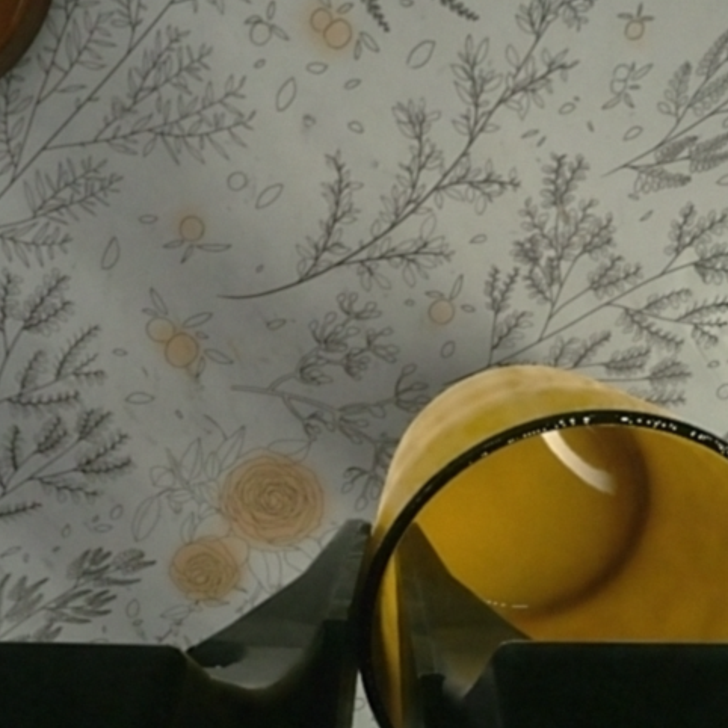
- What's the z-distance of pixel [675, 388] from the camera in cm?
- Roughly 22.9 cm
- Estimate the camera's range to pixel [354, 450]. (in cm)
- Roughly 24.1 cm
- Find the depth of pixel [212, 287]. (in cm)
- Roughly 23.3 cm
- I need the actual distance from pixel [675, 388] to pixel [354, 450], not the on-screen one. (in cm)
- Roughly 12.3 cm
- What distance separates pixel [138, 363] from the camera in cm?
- Roughly 24.0 cm
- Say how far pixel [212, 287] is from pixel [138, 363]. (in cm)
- Roughly 3.9 cm
